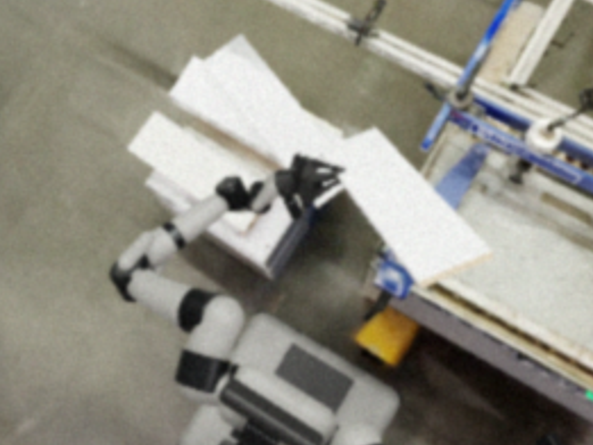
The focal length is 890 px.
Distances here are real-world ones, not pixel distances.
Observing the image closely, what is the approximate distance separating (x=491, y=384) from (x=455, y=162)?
99.0 centimetres

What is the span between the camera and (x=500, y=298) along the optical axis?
1.930 meters

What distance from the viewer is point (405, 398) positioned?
2.740 meters

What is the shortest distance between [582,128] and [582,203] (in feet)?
0.513

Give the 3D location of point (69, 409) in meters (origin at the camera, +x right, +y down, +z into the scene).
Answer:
(-0.712, 0.588, 2.761)

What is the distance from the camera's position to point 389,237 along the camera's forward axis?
1.633 m

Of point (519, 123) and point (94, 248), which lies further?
point (94, 248)

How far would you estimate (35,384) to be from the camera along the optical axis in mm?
2779

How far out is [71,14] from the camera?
3.014 metres

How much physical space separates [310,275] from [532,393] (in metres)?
0.717

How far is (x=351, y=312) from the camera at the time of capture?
2.792 meters

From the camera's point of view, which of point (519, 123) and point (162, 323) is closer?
point (519, 123)

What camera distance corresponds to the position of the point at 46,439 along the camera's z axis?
2.746 m

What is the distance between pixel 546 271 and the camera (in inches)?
76.27

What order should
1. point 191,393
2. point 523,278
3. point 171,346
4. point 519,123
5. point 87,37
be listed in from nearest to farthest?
point 191,393, point 519,123, point 523,278, point 171,346, point 87,37

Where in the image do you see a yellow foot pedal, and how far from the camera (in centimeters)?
(391, 332), 268.2 centimeters

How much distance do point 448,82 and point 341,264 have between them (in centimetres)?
96.4

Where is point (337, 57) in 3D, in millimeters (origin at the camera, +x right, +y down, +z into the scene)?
(131, -544, 2947)
